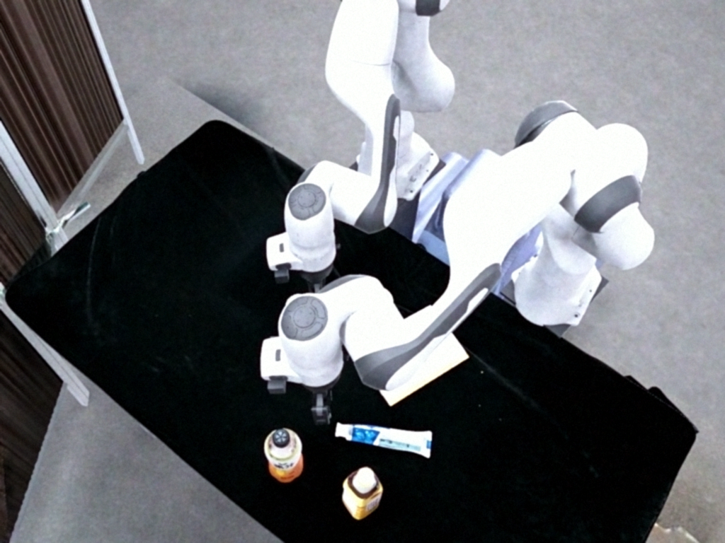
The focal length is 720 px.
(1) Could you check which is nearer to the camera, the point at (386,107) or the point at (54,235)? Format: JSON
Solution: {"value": "point at (386,107)"}
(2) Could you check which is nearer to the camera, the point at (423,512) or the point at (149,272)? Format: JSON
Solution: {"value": "point at (423,512)"}
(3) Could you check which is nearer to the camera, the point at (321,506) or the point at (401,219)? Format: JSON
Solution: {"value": "point at (321,506)"}
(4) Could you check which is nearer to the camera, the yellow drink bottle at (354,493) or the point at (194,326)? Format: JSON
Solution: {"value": "yellow drink bottle at (354,493)"}
